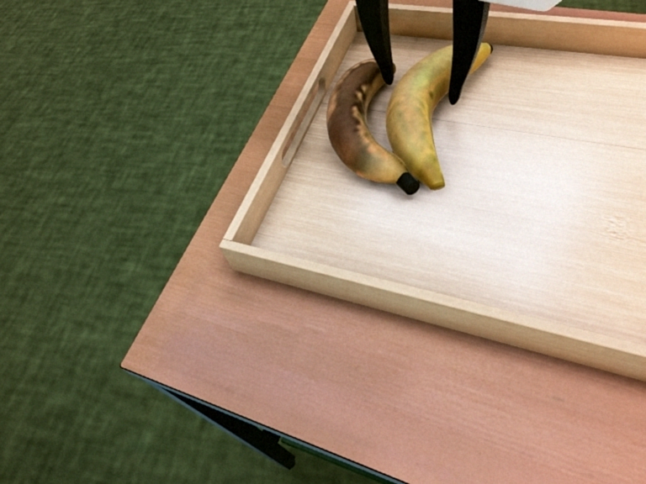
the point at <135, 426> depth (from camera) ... 83.0cm.
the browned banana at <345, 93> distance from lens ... 43.6cm.
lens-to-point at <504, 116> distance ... 43.9cm.
